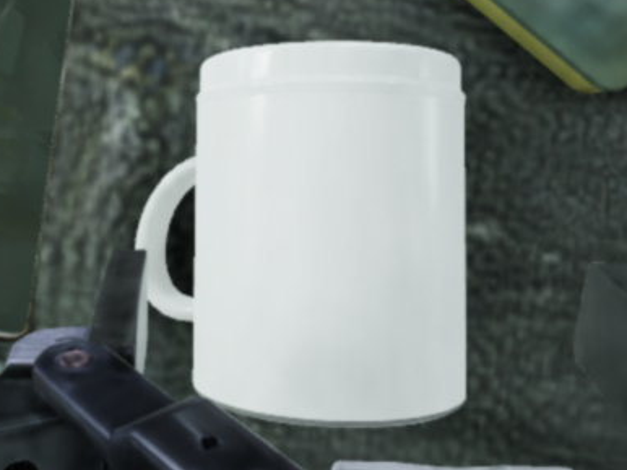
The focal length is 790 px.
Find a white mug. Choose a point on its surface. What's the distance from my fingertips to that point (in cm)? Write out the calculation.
Where the fingertips would meet: at (352, 270), depth: about 17.0 cm
White mug: at (379, 173), depth: about 17.5 cm
Ahead = object depth - fingertip depth = 17.5 - 17.0 = 0.5 cm
Right of the fingertips: about 0.7 cm
Down from the fingertips: about -2.1 cm
Distance = sqrt(ahead^2 + right^2 + down^2) = sqrt(0.5^2 + 0.7^2 + (-2.1)^2) = 2.3 cm
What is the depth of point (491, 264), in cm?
24.1
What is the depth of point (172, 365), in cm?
24.1
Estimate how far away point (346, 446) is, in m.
0.239
